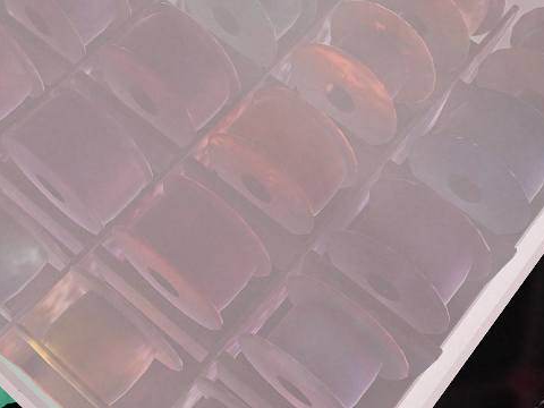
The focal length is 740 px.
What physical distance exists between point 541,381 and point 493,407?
0.014m

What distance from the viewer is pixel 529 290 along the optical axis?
7.36 inches

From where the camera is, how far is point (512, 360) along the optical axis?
0.589 ft

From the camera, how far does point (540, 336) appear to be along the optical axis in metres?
0.182

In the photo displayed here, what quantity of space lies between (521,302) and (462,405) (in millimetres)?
31

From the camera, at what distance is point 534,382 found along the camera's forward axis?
6.99 inches

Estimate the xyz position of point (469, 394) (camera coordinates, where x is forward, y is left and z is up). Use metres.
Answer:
(0.176, -0.047, -0.045)

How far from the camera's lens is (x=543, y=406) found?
0.175m

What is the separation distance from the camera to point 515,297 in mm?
186

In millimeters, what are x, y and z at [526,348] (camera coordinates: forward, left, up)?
(181, -62, -35)

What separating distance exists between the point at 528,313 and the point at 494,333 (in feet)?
0.035

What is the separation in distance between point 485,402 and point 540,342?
2.1 cm

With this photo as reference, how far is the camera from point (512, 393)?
176 millimetres

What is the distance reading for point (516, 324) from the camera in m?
0.183

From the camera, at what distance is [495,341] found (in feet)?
0.595

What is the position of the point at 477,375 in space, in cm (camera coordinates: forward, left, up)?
(17.8, -4.9, -4.1)
